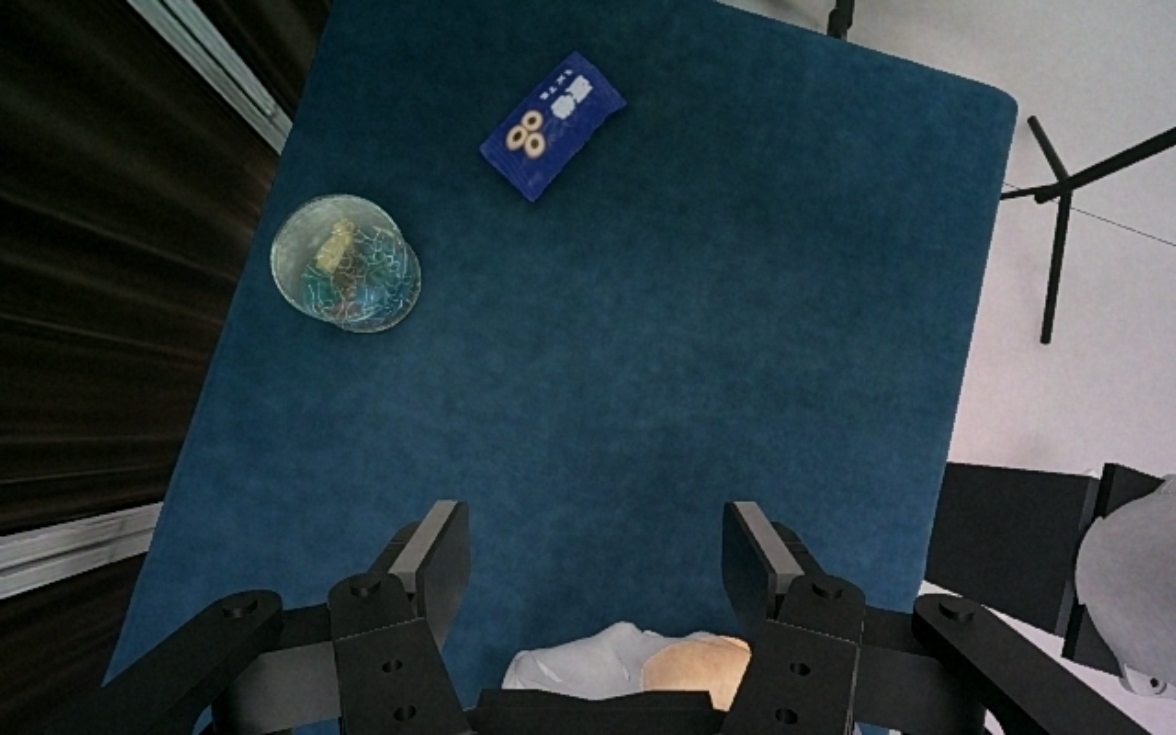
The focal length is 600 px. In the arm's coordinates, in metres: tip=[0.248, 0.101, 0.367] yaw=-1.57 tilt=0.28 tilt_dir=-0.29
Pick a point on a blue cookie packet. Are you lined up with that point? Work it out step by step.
Blue cookie packet: pixel (528, 155)
Going straight down, the gripper lands at: (560, 457)
Offset right in the picture ≈ -0.029 m
Offset up in the picture ≈ 0.247 m
Picture right, in the arm's axes = (cos(yaw), sin(yaw)) = (cos(-1.57), sin(-1.57)) = (0.001, -1.000)
Picture up, in the arm's axes = (-sin(yaw), cos(yaw)) = (1.000, 0.001)
Move = offset right × picture right + offset up × picture up = -0.029 × (0.001, -1.000) + 0.247 × (1.000, 0.001) = (0.247, 0.029) m
Target = tip + move = (0.248, 0.101) + (0.247, 0.029) = (0.495, 0.130) m
Length of the move = √(0.247² + 0.029²) = 0.249 m
Lined up (within 0.02 m)? 0.249 ≥ 0.02, so no
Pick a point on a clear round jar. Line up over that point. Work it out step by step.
Clear round jar: pixel (405, 305)
Going straight down, the gripper lands at: (560, 457)
Offset right in the picture ≈ -0.124 m
Offset up in the picture ≈ 0.119 m
Picture right, in the arm's axes = (cos(yaw), sin(yaw)) = (cos(-1.57), sin(-1.57)) = (0.001, -1.000)
Picture up, in the arm's axes = (-sin(yaw), cos(yaw)) = (1.000, 0.001)
Move = offset right × picture right + offset up × picture up = -0.124 × (0.001, -1.000) + 0.119 × (1.000, 0.001) = (0.119, 0.124) m
Target = tip + move = (0.248, 0.101) + (0.119, 0.124) = (0.367, 0.225) m
Length of the move = √(0.119² + 0.124²) = 0.172 m
Lined up to begin with (within 0.02 m)? 0.172 ≥ 0.02, so no
